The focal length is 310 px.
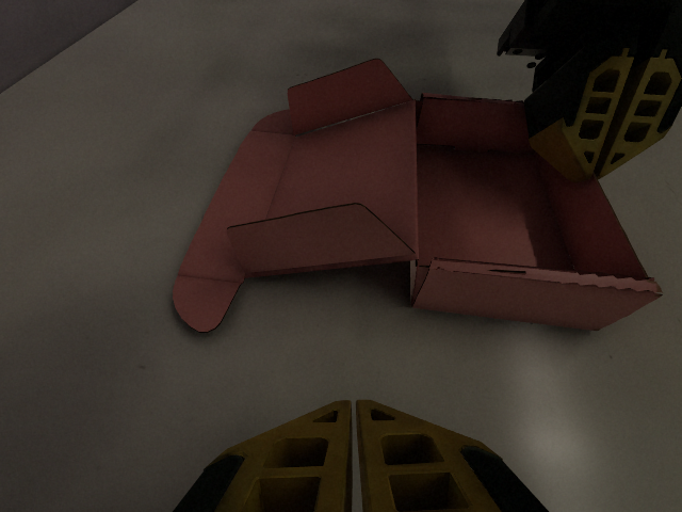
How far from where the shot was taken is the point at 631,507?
125mm

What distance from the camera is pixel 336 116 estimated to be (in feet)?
0.78

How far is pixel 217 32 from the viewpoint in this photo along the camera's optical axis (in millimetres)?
382

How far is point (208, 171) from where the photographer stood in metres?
0.24

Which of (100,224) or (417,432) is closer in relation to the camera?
(417,432)

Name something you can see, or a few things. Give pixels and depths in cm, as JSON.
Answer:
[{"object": "pink cardboard box", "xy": [471, 230], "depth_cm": 20.3}]

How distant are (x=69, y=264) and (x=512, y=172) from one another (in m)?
0.31

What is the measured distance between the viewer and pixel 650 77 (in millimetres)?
162

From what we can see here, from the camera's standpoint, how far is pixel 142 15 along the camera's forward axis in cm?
40.9

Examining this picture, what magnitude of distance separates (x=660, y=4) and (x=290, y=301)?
0.23 meters

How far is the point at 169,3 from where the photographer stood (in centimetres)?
43.5

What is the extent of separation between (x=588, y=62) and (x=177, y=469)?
10.72 inches

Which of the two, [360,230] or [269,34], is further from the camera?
[269,34]

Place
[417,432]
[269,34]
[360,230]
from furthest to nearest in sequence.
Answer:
1. [269,34]
2. [360,230]
3. [417,432]

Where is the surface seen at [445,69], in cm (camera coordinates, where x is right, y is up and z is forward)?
(11.4, 20.3, 33.7)

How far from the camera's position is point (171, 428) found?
13.8 centimetres

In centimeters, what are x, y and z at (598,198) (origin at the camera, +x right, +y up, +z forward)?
(14.4, 3.2, 17.3)

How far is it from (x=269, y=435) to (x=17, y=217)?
0.25 m
